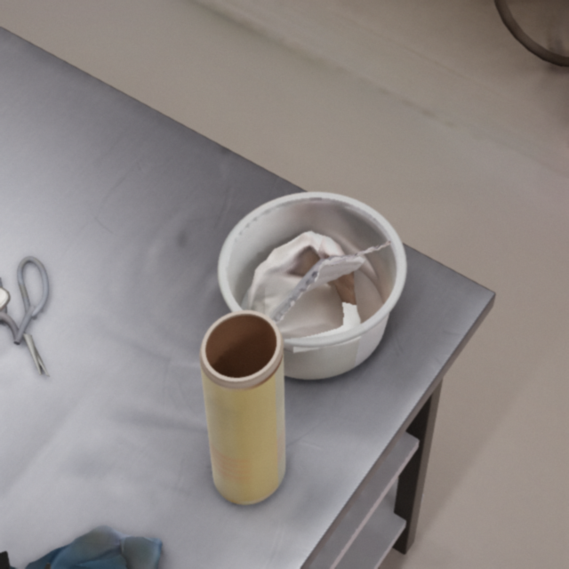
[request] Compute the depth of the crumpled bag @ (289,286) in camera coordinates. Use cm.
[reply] 188
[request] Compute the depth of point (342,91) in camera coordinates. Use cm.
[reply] 328
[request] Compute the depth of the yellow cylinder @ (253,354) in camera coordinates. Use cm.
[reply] 169
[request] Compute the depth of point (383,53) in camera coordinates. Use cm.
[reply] 334
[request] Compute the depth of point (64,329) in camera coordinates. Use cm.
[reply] 197
